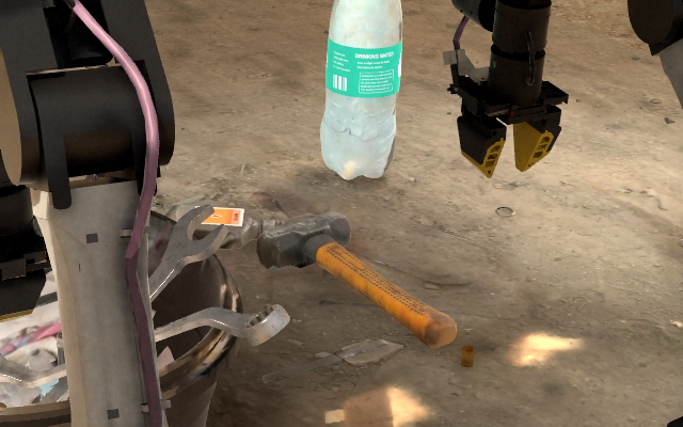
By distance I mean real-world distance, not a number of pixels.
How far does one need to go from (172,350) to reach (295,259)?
0.816 ft

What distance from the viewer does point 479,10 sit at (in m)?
1.544

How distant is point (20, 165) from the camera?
821 mm

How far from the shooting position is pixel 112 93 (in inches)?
32.92

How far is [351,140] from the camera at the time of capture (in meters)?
1.656

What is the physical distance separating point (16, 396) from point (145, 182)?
1.381ft

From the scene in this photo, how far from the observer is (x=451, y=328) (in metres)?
1.356

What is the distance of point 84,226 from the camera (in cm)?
83.5

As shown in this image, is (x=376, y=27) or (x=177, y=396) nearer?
(x=177, y=396)

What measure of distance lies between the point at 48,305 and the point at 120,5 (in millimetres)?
449

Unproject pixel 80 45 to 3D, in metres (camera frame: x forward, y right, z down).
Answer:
(0.882, -0.157, -0.101)

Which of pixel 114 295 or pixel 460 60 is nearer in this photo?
pixel 114 295

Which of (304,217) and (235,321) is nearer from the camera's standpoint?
(235,321)

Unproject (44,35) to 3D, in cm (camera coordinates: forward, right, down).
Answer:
(83.7, -17.0, -10.2)

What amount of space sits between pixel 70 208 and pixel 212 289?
355 mm

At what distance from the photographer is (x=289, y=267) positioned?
1.479 metres

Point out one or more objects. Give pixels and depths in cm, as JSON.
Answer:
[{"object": "clear water bottle", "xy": [363, 111], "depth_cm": 164.2}, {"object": "silver ring wrench", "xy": [223, 318], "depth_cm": 108.2}, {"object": "orange handled hammer", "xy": [322, 249], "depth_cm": 145.8}, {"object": "silver open-end wrench", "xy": [184, 243], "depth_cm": 119.7}]

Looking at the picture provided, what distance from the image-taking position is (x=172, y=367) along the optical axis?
3.396 feet
